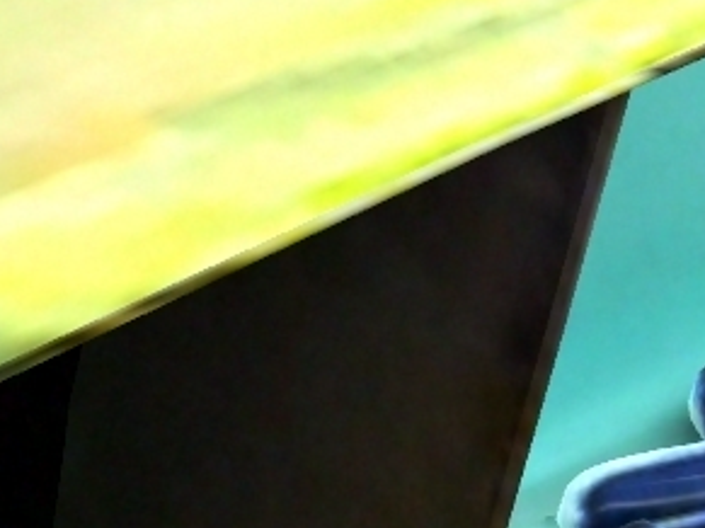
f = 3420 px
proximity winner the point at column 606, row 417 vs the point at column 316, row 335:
The point at column 316, row 335.
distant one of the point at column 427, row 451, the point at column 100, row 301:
The point at column 427, row 451.
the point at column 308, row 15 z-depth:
22 inches.
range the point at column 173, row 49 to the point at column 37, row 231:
2 inches.
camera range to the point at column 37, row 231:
20 inches.
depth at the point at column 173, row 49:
21 inches.
